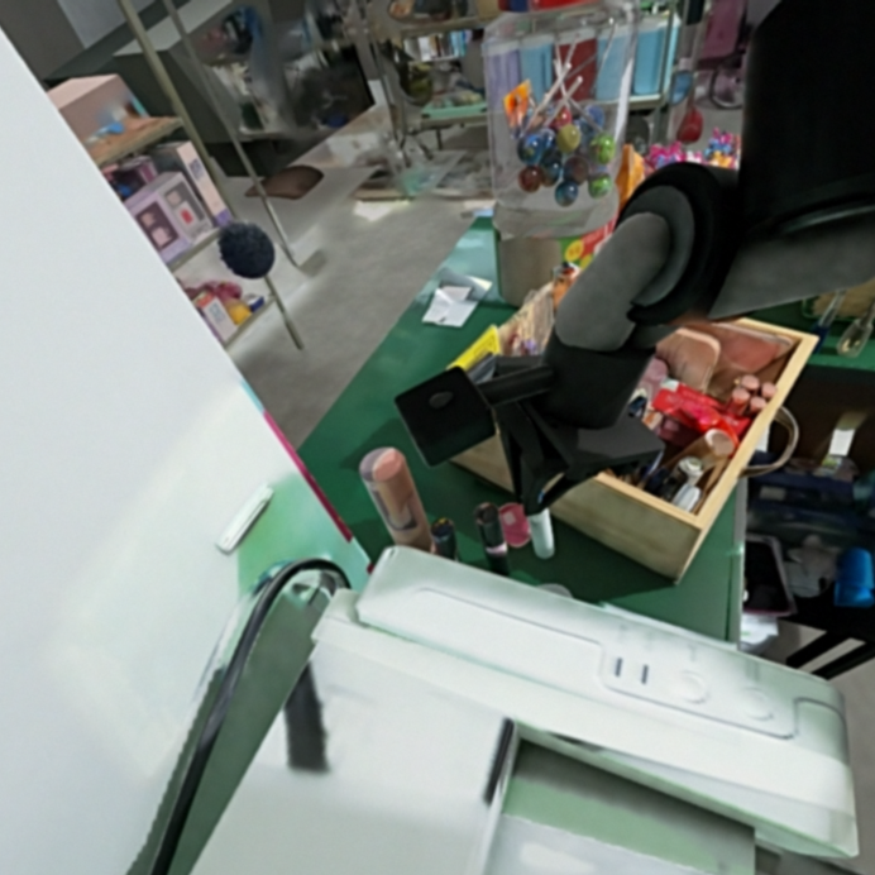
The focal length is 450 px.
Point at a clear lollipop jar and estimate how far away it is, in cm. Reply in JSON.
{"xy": [563, 77], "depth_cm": 44.9}
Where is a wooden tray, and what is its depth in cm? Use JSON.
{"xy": [663, 545], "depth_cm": 35.9}
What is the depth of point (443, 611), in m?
0.213
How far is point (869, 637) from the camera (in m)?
0.913
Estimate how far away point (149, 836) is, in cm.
23.0
